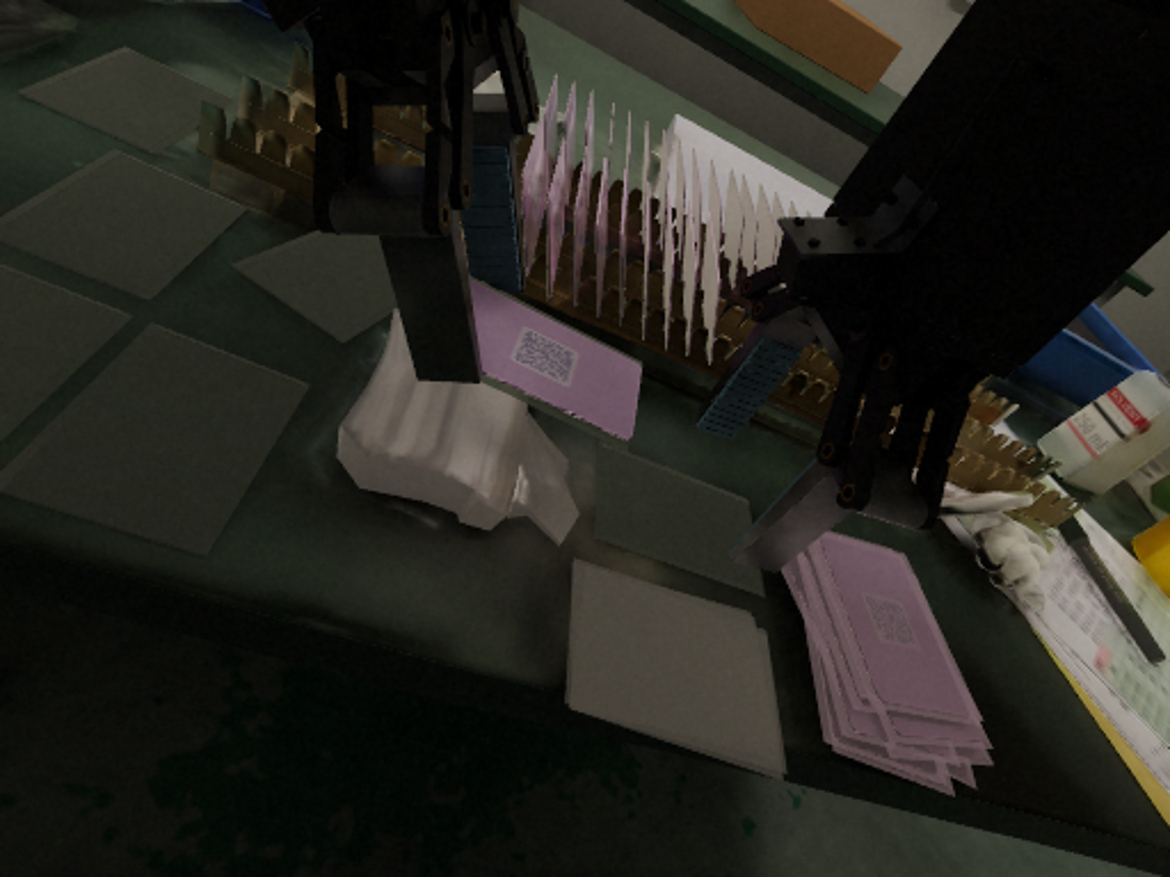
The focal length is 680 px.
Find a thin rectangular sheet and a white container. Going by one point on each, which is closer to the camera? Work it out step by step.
Thin rectangular sheet: pixel (138, 108), depth ≈ 35.9 cm
White container: pixel (1084, 441), depth ≈ 59.2 cm
Compare the depths: 35.9 < 59.2
Closer to the camera: thin rectangular sheet
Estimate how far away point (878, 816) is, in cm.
122.0
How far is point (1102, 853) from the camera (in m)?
0.343
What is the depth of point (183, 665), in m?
0.883
